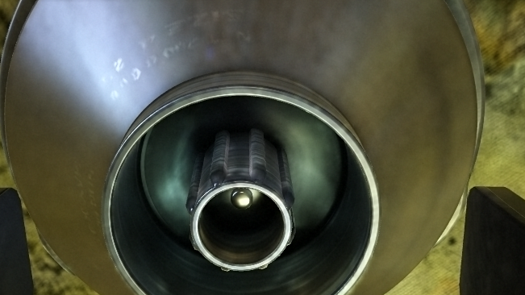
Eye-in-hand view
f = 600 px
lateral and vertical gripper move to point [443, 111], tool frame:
right by 4.7 centimetres; up by 1.5 centimetres
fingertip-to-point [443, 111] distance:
6.3 centimetres
